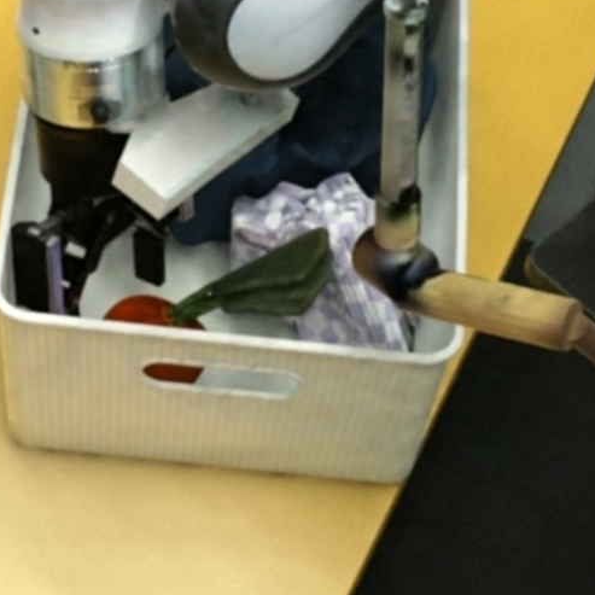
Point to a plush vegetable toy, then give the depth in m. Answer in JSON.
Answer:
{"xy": [291, 279], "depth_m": 1.386}

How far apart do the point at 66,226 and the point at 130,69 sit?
0.390 feet

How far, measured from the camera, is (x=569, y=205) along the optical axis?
2521 mm

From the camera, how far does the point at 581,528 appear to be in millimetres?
2358

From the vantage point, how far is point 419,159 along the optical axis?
1.641 m

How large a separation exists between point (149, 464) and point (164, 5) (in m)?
0.328

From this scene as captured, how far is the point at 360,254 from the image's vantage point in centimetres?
129.7

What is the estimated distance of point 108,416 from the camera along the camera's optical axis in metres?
1.423

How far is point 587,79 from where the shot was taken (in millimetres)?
1718

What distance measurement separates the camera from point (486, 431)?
2421mm

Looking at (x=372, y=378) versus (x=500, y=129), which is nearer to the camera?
(x=372, y=378)

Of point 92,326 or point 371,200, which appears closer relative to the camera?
point 92,326

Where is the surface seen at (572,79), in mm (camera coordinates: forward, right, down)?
(1716, 213, -169)

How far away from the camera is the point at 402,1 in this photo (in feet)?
3.799

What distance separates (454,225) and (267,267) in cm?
12.3

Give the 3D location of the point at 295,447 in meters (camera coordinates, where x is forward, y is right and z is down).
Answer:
(1.439, -0.002, 0.098)

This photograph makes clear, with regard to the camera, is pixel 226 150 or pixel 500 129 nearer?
pixel 226 150

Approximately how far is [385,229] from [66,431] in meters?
0.296
